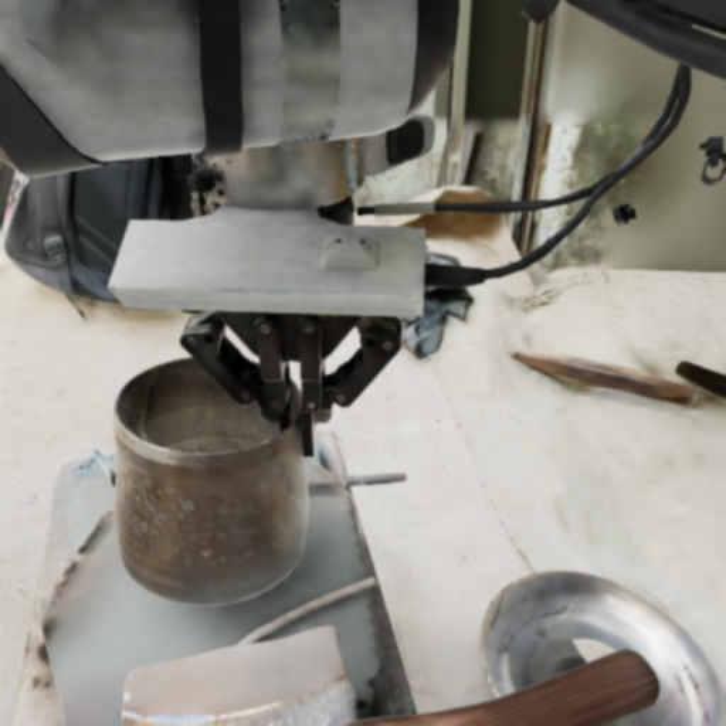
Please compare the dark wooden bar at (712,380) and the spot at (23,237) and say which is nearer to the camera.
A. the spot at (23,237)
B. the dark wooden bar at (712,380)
B. the dark wooden bar at (712,380)

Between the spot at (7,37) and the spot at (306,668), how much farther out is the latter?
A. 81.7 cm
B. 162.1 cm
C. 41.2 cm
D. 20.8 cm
D. 20.8 cm

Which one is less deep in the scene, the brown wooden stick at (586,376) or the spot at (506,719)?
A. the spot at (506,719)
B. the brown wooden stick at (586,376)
A. the spot at (506,719)

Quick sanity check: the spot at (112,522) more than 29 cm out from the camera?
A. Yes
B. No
A. Yes

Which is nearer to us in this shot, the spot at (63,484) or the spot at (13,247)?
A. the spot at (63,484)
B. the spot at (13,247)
A. the spot at (63,484)

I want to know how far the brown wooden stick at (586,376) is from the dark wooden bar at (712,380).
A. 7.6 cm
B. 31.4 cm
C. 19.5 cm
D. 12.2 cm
C. 19.5 cm

